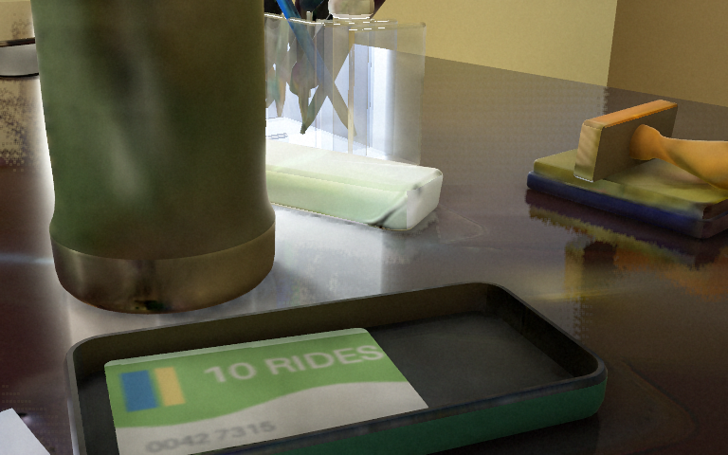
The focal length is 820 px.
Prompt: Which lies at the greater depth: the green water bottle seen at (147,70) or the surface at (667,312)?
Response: the surface at (667,312)

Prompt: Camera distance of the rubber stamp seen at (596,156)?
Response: 39.0 cm

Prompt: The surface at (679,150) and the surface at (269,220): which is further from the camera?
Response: the surface at (679,150)

